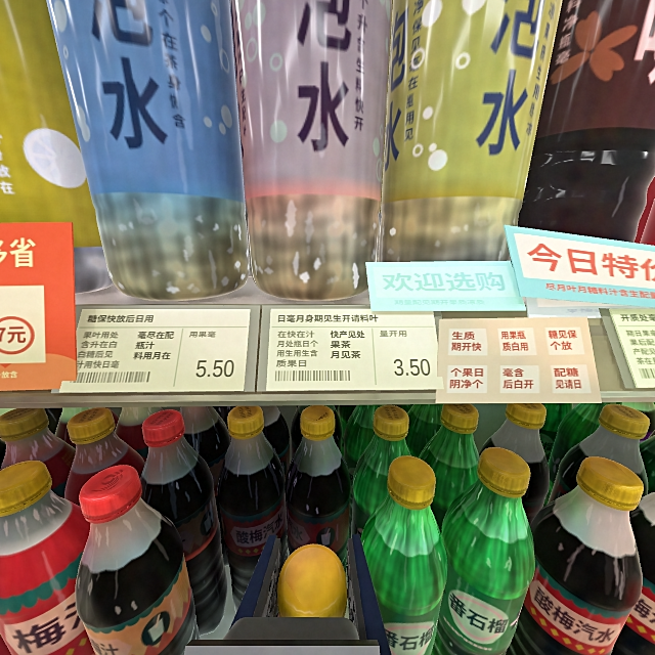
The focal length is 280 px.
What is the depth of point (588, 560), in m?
0.180
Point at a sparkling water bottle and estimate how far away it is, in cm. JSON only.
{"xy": [305, 166], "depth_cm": 10.2}
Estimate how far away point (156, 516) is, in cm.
19.3
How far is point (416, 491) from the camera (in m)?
0.169
